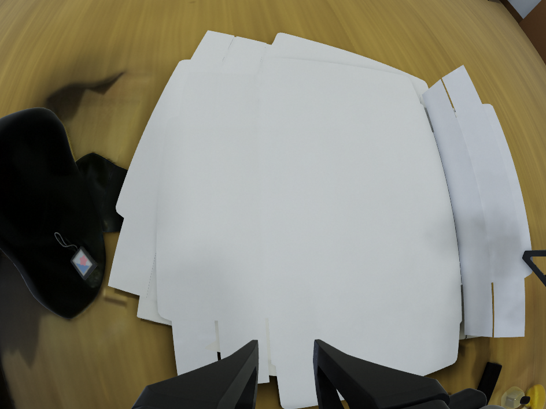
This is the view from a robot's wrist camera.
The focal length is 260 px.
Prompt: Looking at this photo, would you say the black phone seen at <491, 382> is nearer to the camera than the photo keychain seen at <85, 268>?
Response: Nope

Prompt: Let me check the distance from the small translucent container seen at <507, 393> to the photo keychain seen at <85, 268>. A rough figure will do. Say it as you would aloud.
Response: Ninety-nine centimetres

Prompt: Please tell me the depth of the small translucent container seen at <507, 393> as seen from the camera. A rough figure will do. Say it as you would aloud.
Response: Thirty-six centimetres

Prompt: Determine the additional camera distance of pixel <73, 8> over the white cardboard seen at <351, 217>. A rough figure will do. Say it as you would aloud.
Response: Ten centimetres

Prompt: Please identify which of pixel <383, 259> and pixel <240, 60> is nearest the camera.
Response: Pixel <383, 259>

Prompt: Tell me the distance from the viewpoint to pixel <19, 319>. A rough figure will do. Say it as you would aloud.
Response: Twenty-nine centimetres

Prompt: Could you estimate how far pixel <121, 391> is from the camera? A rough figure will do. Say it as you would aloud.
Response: Thirty centimetres

